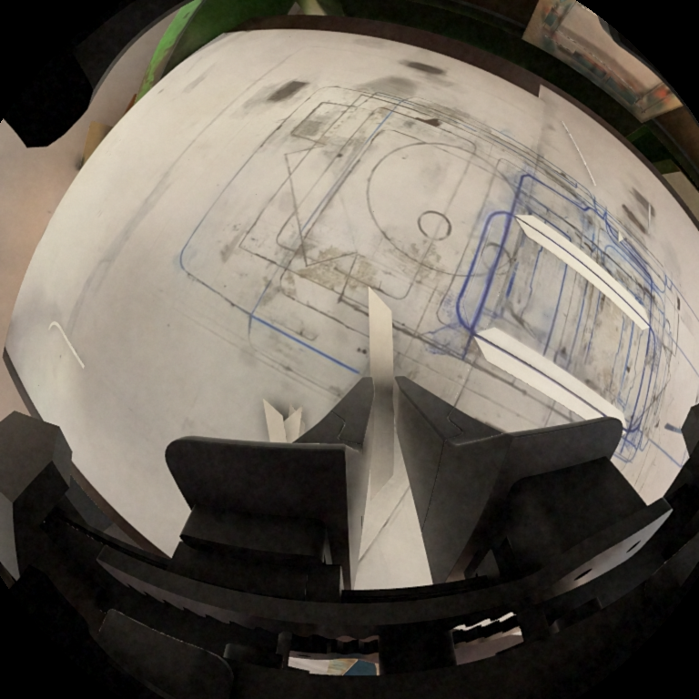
Is it the surface at column 179, row 396 or the surface at column 347, row 72 that's closer to the camera?
A) the surface at column 347, row 72
B) the surface at column 179, row 396
=> B
Which one is deeper in the image, the surface at column 233, row 116 or the white strip at column 271, row 420?
A) the surface at column 233, row 116
B) the white strip at column 271, row 420
=> A
How much distance separates the camera from the surface at column 402, row 45?
A) 0.117 m
B) 0.186 m
C) 0.295 m
D) 0.073 m
=> B
How far would I have to move to get from the white strip at column 271, row 420 to the surface at column 179, row 396 in a straight line?
A) 0.473 m
B) 0.063 m
C) 0.242 m
D) 0.124 m
=> B
please estimate depth for the surface at column 107, row 154
A) 0.379 m
B) 0.183 m
=> B
distance camera the surface at column 351, row 427
A) 0.065 m
B) 0.041 m
C) 0.104 m
=> A
the camera and the surface at column 546, row 359 less than 0.063 m apart?
A) No
B) Yes
=> A
